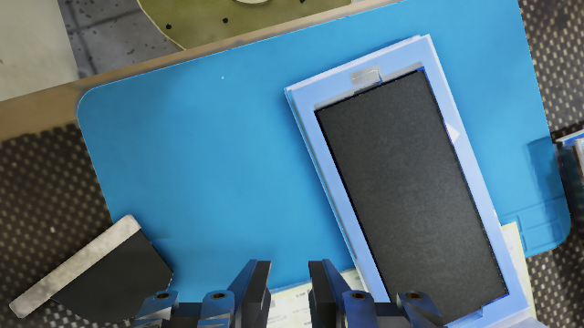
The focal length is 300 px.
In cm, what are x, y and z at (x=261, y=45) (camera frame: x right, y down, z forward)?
(-2.1, -8.3, 20.7)

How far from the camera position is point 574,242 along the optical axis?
233 millimetres

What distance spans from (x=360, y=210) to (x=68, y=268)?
20.1cm

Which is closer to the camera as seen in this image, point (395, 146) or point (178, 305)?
point (178, 305)

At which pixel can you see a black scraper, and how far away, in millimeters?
(120, 266), 202 millimeters

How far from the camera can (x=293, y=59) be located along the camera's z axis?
20.9cm

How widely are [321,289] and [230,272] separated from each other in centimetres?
10.7

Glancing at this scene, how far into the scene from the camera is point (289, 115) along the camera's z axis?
8.27 inches

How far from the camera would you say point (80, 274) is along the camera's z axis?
0.202m

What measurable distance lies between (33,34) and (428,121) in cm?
108.4

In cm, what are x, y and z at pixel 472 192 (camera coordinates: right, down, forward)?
(12.4, 2.0, 20.5)

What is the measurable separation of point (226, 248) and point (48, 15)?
113.1cm

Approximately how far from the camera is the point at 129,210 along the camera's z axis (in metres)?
0.205

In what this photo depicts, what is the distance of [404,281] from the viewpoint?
0.206 m

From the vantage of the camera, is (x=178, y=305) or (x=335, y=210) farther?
(x=335, y=210)

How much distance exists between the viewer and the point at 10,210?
20.3 centimetres

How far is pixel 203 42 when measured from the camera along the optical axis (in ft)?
2.271

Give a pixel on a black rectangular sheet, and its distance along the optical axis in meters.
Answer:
(408, 145), 0.203 meters

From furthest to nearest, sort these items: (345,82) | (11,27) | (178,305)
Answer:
1. (11,27)
2. (345,82)
3. (178,305)
